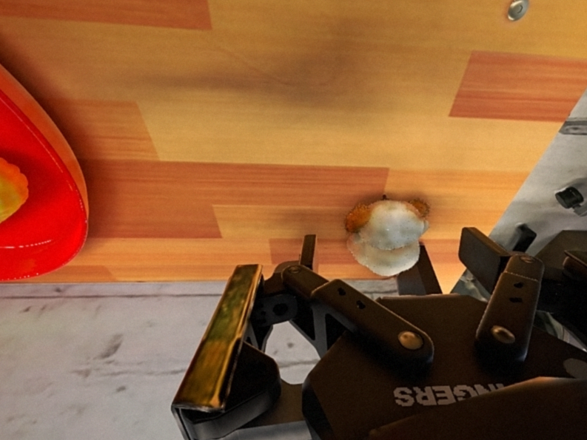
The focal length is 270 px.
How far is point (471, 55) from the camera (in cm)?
11.7
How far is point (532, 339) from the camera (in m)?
0.078
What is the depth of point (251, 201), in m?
0.164
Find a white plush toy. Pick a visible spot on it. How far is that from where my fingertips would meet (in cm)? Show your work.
Where the fingertips would meet: at (384, 235), depth ~ 17.2 cm
White plush toy: at (386, 224), depth ~ 14.0 cm
Ahead = object depth - fingertip depth = 14.0 - 17.2 = -3.2 cm
Right of the fingertips ~ -0.5 cm
Down from the fingertips ~ -0.7 cm
Distance = sqrt(ahead**2 + right**2 + down**2) = sqrt((-3.2)**2 + (-0.5)**2 + (-0.7)**2) = 3.3 cm
